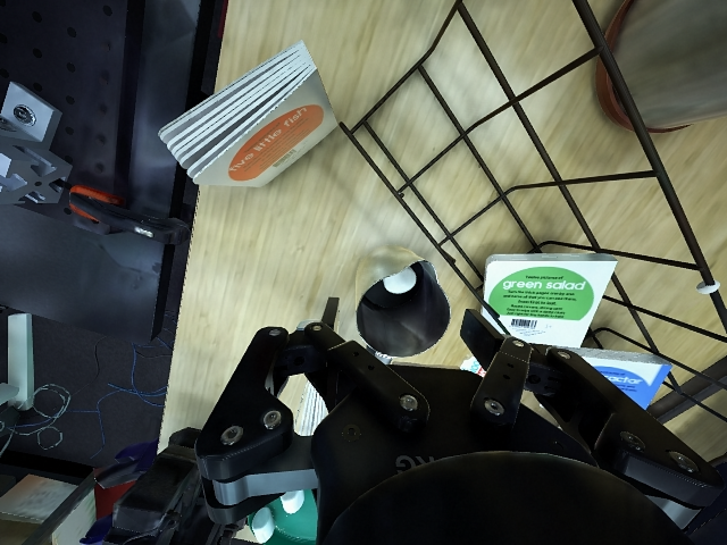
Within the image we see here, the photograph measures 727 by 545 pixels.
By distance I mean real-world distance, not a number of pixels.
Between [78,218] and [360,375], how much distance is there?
0.333m

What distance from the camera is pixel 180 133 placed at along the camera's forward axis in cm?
12.5

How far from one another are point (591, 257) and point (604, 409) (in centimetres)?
15.5

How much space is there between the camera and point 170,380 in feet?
0.967

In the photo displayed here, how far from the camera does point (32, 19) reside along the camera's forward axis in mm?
187

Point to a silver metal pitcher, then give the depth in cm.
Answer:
(389, 336), 20.7 cm

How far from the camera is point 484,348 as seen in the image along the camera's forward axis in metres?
0.133

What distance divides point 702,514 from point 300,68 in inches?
83.05

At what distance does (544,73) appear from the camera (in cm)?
19.5

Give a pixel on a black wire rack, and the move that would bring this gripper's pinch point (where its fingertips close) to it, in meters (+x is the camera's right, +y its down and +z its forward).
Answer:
(693, 246), offset (0.155, -0.039, -0.044)

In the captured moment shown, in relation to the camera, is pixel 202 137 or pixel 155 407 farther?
pixel 155 407

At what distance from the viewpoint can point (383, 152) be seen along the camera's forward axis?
213mm

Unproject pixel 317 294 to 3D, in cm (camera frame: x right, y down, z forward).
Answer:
(-5.0, 2.4, 25.8)

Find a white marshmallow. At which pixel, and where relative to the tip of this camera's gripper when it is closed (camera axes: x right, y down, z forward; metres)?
[262, 527], offset (-0.172, 0.347, 0.171)

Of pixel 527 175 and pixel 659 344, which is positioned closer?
pixel 527 175

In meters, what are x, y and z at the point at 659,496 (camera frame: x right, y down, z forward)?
(0.081, 0.062, 0.065)

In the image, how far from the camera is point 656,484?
0.065 metres

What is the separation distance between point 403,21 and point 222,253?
25.7cm

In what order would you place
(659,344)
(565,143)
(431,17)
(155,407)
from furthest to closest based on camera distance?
(155,407)
(659,344)
(565,143)
(431,17)

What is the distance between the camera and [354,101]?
0.659 ft
